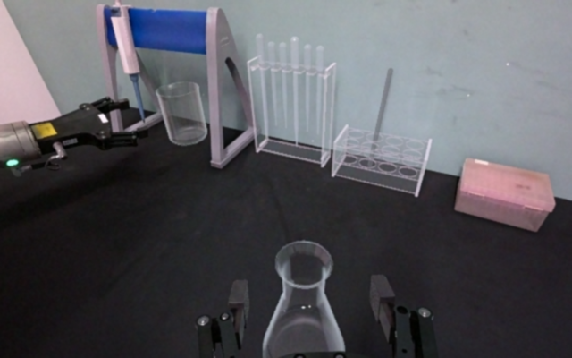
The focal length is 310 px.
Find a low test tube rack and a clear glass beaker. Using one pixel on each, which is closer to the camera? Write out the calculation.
Low test tube rack: pixel (381, 167), depth ≈ 59.9 cm
Clear glass beaker: pixel (187, 118), depth ≈ 66.7 cm
Comparison: 59.9 < 66.7
Answer: low test tube rack
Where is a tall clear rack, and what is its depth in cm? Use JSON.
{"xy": [327, 115], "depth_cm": 56.4}
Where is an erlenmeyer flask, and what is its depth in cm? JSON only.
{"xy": [305, 303], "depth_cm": 24.8}
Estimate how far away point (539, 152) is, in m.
0.502
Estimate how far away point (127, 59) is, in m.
0.613
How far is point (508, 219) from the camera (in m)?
0.470
